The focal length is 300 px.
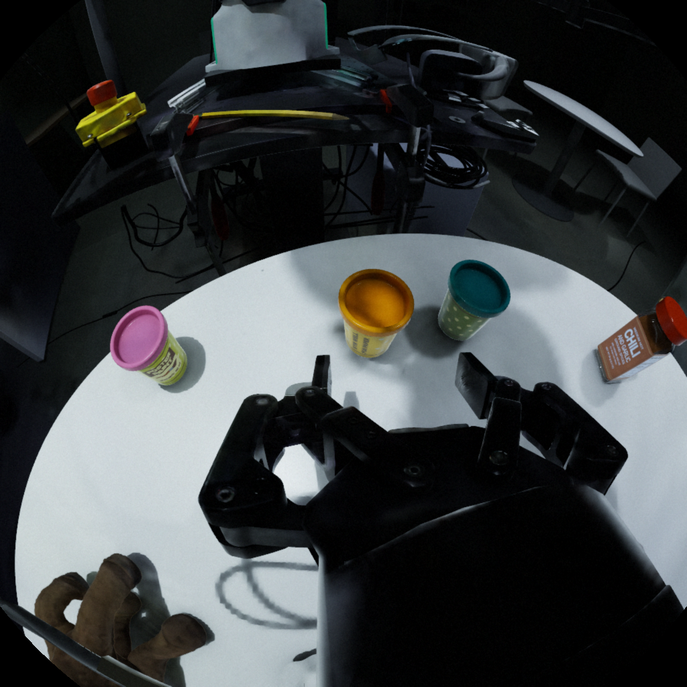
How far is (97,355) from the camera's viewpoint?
985 millimetres

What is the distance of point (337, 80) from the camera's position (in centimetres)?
30.1

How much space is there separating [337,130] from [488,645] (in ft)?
1.06

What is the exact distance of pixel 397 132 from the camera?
0.801 ft

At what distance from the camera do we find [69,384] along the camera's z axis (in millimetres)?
917

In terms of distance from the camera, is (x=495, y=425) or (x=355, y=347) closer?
(x=495, y=425)

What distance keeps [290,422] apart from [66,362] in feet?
5.01

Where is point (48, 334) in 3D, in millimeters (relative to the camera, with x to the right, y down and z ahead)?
(-1547, -48, 1017)

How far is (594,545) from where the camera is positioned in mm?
25

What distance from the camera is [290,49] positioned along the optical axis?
8.96 inches

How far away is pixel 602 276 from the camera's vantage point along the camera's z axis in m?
1.29

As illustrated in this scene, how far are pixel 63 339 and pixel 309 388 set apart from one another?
1.63 meters

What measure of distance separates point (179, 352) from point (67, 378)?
1335 millimetres

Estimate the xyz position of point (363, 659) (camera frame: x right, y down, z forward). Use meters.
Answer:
(0.003, 0.045, 0.025)

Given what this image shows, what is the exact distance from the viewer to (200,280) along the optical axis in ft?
3.78

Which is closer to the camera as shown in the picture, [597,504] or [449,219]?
[597,504]

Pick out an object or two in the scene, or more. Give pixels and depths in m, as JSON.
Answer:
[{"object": "yellow pencil", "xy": [306, 113], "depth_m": 0.217}, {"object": "headset", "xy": [438, 74], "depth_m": 0.281}, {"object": "red lidded spice jar", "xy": [645, 342], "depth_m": 0.167}, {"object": "emergency stop button", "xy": [123, 123], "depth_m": 0.185}]

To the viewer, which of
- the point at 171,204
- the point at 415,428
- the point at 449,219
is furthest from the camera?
the point at 171,204
